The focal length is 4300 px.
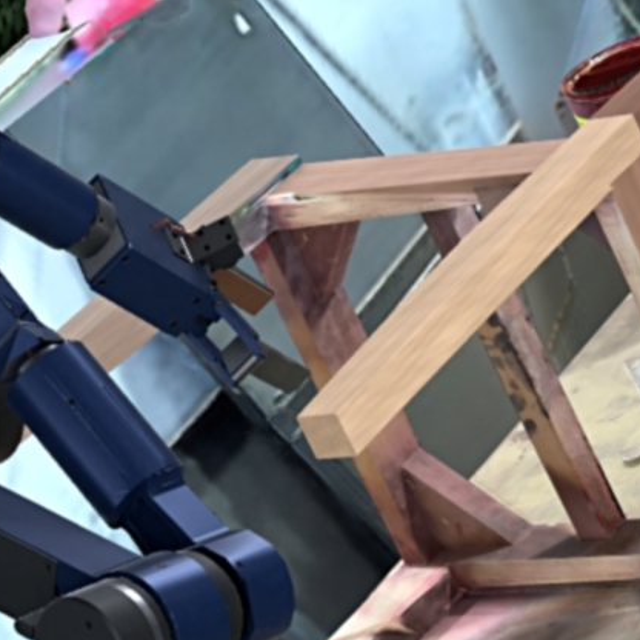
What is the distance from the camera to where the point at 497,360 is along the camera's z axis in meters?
3.769

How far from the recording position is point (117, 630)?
2493 mm

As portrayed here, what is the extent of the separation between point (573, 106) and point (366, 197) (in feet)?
1.945

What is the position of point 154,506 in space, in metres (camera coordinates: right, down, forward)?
(-0.100, 0.113, 2.614)

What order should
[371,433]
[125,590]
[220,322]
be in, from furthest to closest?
[220,322]
[371,433]
[125,590]

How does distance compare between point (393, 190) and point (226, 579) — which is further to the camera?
point (393, 190)

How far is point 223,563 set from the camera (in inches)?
103.72

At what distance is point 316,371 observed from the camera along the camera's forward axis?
3881 millimetres

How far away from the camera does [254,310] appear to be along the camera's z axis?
294.1 centimetres

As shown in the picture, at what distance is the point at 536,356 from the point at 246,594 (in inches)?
48.18

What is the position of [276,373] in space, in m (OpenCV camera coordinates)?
(-0.029, 0.035, 2.866)

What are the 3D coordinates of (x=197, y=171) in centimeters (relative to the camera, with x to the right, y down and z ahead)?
(-13.9, -16.9, 488.6)

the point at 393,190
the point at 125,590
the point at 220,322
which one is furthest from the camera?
the point at 220,322

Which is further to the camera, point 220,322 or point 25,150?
point 220,322

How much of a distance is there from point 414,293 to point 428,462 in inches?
21.49

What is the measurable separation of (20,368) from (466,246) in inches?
33.64

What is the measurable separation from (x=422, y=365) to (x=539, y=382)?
0.449m

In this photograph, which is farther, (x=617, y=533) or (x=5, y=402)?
(x=617, y=533)

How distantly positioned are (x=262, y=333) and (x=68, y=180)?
2.056 m

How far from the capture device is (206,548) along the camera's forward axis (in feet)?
8.494

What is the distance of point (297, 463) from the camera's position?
16.096 feet

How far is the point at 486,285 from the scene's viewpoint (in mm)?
3405

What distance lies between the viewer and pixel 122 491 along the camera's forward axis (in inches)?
102.88
